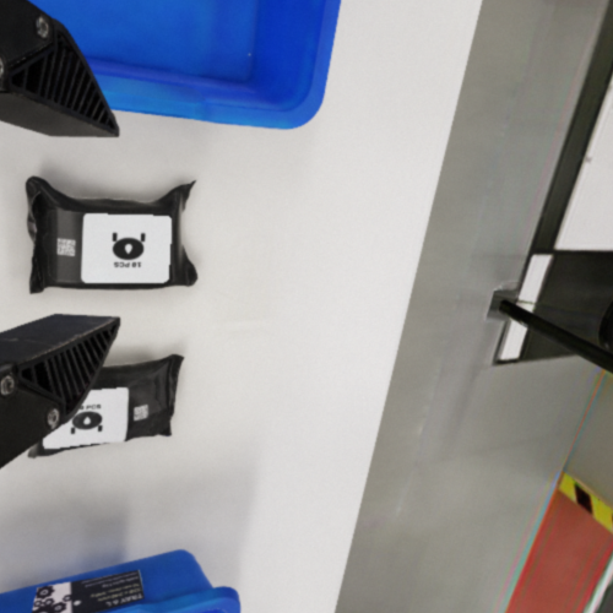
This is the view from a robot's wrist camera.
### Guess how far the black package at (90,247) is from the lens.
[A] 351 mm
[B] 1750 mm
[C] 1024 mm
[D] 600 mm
A

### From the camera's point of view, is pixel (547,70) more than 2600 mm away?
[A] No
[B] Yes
A

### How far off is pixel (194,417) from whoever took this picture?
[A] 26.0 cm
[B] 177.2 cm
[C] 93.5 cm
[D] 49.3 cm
D

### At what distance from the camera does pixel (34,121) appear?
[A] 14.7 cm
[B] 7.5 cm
A

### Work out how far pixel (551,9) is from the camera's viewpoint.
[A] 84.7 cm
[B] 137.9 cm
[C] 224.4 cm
B

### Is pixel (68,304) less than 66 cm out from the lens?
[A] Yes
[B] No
A

